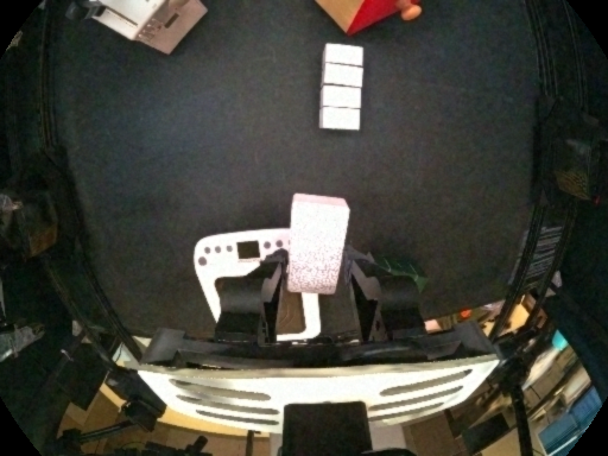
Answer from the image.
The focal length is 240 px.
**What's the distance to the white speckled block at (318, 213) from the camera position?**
around 15.2 centimetres

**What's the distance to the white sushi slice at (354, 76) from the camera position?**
around 19.8 centimetres

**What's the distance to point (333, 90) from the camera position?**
around 20.4 centimetres

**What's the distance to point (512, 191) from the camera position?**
around 28.5 centimetres

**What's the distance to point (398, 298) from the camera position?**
around 9.9 centimetres

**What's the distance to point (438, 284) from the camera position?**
around 34.9 centimetres

